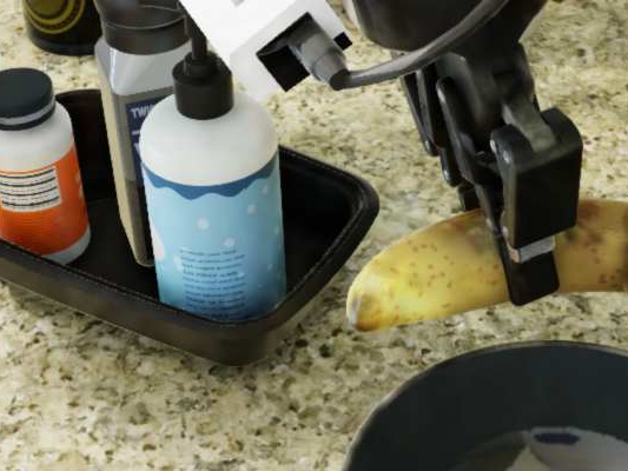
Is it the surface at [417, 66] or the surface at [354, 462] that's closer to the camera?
The surface at [417, 66]
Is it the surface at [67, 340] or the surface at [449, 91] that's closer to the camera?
The surface at [449, 91]
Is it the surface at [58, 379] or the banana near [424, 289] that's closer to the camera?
The banana near [424, 289]
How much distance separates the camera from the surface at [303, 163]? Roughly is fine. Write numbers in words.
Seventy-eight centimetres
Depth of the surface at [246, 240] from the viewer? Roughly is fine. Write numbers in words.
Sixty-nine centimetres
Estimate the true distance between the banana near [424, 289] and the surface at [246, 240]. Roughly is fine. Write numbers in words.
Fourteen centimetres
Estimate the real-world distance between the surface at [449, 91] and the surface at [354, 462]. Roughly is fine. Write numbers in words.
Sixteen centimetres
